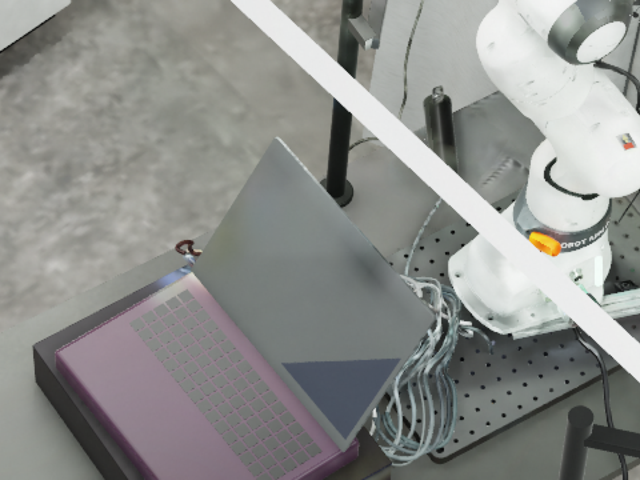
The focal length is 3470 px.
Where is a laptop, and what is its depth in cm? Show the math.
Pixel: (183, 358)
Endpoints: (138, 470), (371, 242)
Apparent span = √((371 − 138)² + (470 − 242)²) = 326 px
True span ≈ 41.5 cm
Depth = focal length × true span ÷ apparent span = 3470 × 41.5 ÷ 326 = 441.7 cm
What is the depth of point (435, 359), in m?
4.60
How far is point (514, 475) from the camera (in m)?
4.57
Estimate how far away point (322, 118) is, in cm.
591.9
